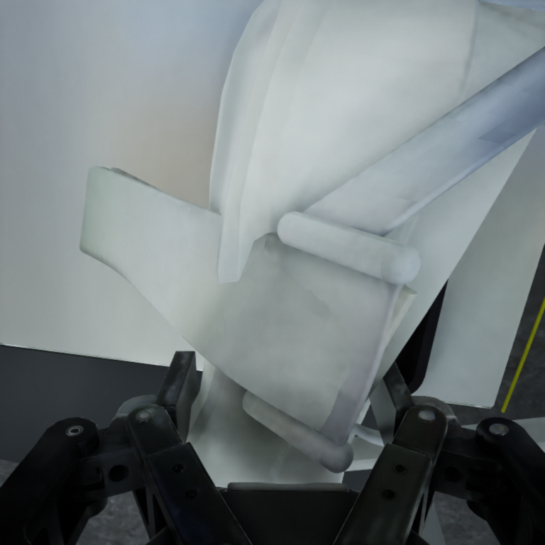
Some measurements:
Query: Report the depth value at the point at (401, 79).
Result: Looks like 12.5 centimetres.
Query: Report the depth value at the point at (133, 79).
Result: Looks like 28.9 centimetres.
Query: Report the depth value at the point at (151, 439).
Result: Looks like 13.0 centimetres.
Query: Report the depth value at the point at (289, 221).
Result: Looks like 12.6 centimetres.
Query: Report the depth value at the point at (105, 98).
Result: Looks like 29.5 centimetres.
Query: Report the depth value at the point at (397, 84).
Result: Looks like 12.6 centimetres.
